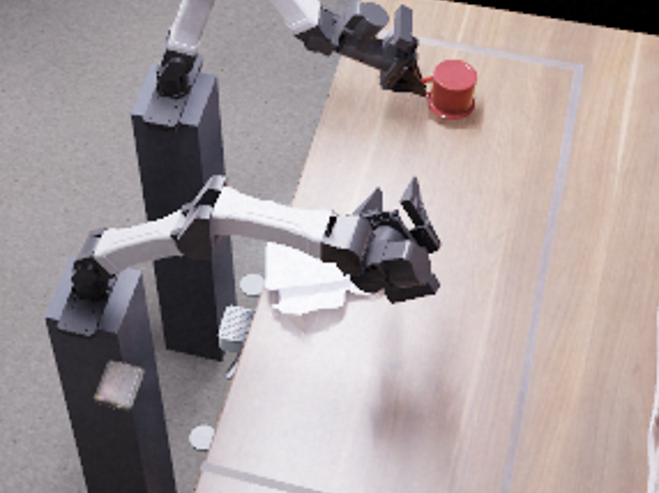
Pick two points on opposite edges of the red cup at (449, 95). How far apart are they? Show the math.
Actual size: about 11.4 cm
Opposite edges: (449, 60), (449, 119)
Apparent size = 119 - 60 = 59 px
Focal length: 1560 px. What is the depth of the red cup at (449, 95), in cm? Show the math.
Depth = focal length * actual size / apparent size = 1560 * 11.4 / 59 = 301.4 cm
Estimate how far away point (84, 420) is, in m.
3.074
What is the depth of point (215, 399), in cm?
366.1
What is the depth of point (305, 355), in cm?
271.3
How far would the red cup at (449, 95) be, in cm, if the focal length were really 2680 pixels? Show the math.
Depth = focal length * actual size / apparent size = 2680 * 11.4 / 59 = 517.8 cm
